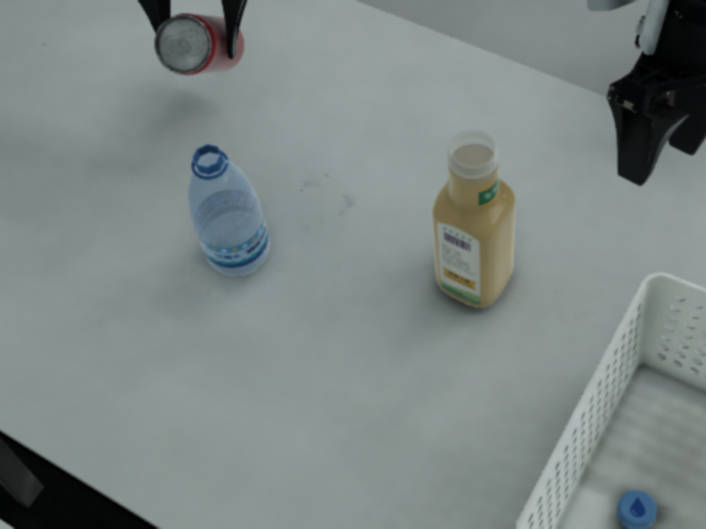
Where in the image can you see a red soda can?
[184,44]

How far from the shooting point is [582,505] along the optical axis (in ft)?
3.27

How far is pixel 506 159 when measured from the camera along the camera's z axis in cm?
119.0

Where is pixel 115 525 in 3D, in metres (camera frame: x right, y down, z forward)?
(-0.361, 0.399, 1.805)

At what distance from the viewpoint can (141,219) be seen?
3.919 feet

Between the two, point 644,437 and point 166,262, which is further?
point 166,262

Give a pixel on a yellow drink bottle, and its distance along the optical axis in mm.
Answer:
[488, 255], 1023 mm

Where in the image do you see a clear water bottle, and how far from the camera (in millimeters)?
[243, 230], 1082 millimeters

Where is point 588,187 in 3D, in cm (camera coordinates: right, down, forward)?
(23.0, -7.5, 116.3)

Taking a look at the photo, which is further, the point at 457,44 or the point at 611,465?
the point at 457,44

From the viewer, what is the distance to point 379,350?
1.09 metres

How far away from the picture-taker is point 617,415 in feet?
3.40

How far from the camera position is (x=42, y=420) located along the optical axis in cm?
108.8

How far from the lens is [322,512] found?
1.02m

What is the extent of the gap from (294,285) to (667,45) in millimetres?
455

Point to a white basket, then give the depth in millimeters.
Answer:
(633, 407), 1039 millimeters

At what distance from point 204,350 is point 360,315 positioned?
0.15 meters

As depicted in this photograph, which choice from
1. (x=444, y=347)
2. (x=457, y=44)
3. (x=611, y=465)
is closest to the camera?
(x=611, y=465)

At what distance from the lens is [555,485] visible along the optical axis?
923 millimetres

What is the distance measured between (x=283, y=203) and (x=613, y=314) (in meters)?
0.34

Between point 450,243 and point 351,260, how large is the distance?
14.6 centimetres
